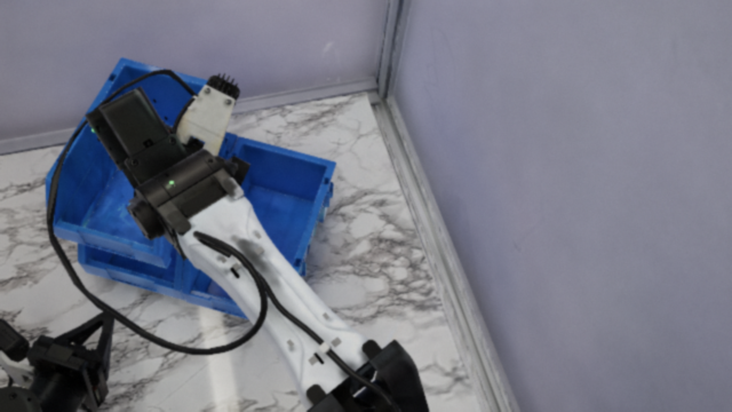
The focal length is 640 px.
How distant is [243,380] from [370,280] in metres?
0.235

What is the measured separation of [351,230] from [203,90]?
0.400 meters

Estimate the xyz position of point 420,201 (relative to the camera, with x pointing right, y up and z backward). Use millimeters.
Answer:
(94, 7, -1096)

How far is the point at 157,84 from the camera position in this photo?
34.17 inches

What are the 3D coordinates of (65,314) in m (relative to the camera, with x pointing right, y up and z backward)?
(-0.428, -0.154, -0.908)

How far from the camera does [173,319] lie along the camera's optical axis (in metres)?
0.917

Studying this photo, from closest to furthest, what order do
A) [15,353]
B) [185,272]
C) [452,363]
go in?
1. [15,353]
2. [185,272]
3. [452,363]

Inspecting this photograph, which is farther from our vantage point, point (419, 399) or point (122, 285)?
point (122, 285)

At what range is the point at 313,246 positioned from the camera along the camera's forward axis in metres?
0.993

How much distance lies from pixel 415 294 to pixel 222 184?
507 millimetres

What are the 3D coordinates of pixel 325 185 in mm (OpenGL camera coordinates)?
(-58, 29, -915)

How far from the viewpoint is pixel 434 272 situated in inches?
40.64

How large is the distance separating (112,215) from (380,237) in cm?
39.6

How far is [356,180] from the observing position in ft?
3.480

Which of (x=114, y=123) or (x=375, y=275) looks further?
(x=375, y=275)

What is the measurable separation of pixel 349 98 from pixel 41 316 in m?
0.605

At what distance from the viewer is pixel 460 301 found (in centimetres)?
101.1

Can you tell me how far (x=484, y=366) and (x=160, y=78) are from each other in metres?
0.624

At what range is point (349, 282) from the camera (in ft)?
3.177

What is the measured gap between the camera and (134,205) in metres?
0.534

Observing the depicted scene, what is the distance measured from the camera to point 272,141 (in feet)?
3.563

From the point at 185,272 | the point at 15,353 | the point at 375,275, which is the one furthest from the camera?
the point at 375,275

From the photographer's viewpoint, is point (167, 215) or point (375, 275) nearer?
point (167, 215)
